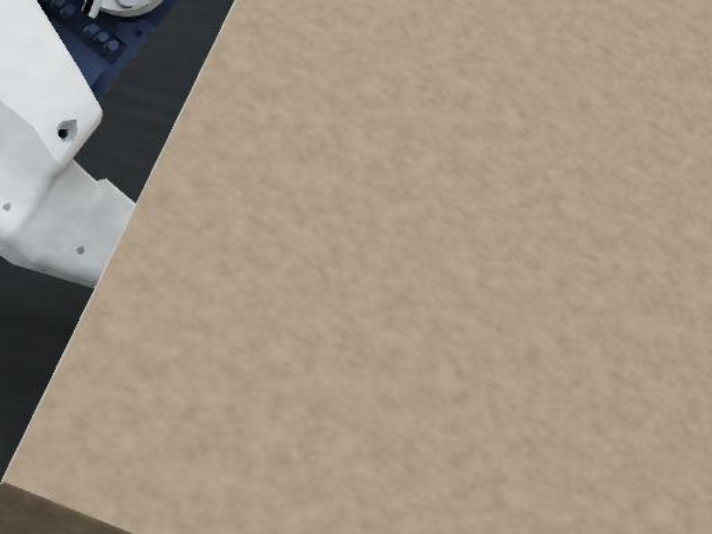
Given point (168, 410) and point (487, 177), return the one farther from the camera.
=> Point (487, 177)
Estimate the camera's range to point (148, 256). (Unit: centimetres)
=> Roughly 25.8 cm
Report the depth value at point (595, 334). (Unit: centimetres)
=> Roughly 28.1 cm
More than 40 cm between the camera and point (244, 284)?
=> No
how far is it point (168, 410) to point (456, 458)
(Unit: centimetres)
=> Roughly 4.4 cm
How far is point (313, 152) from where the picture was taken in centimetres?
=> Roughly 28.4 cm
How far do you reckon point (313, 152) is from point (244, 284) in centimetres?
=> Roughly 3.3 cm
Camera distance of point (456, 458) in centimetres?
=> Roughly 25.5 cm
